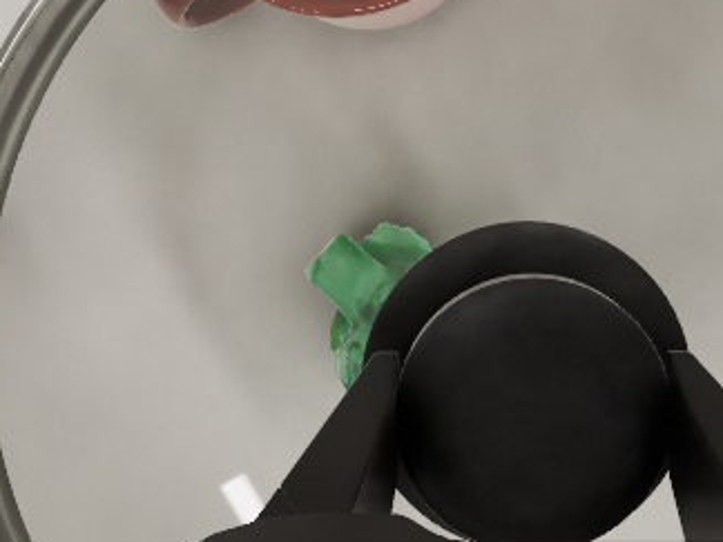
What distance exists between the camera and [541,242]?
0.153 metres

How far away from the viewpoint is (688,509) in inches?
5.14

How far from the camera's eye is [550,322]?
132mm

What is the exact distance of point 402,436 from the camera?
0.140m

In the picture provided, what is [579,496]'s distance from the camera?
0.439 ft

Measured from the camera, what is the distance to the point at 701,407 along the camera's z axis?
0.126 m

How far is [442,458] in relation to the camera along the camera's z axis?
0.137 m

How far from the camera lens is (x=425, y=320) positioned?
0.155m

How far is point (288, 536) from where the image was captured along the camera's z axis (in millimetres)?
38
